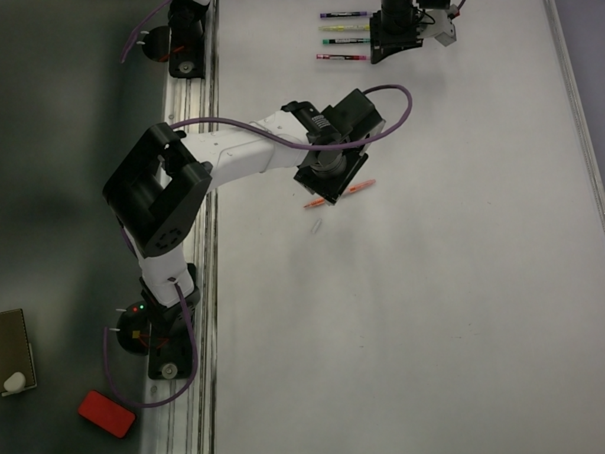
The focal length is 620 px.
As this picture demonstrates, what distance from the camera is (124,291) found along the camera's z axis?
1.094 meters

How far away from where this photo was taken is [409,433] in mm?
1001

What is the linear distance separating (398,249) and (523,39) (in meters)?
0.567

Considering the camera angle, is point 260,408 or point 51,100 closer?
point 260,408

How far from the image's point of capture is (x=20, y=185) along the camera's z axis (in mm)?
1179

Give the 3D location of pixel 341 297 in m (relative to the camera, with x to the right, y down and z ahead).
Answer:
(0.068, 0.123, 1.094)

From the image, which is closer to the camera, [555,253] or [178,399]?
[178,399]

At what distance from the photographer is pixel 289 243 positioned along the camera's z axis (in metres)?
1.135

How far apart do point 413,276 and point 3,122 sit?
2.803 feet

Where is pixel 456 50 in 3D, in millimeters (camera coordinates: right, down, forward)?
(326, -373, 1317)

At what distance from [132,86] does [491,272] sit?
797 mm

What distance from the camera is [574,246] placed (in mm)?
1134

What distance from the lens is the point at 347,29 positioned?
1333 mm

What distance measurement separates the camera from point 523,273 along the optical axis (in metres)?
1.112

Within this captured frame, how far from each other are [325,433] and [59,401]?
0.437 m

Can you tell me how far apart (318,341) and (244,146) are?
0.450m

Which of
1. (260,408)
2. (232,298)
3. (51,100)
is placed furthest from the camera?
(51,100)

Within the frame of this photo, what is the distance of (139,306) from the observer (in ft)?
3.549

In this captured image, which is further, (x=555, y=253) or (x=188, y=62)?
(x=188, y=62)

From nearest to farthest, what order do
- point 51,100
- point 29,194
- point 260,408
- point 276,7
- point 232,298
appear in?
point 260,408, point 232,298, point 29,194, point 51,100, point 276,7

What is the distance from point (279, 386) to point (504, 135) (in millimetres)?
656

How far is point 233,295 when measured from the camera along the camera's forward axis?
1.095 metres

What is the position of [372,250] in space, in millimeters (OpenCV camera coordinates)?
(127, 43, 1130)
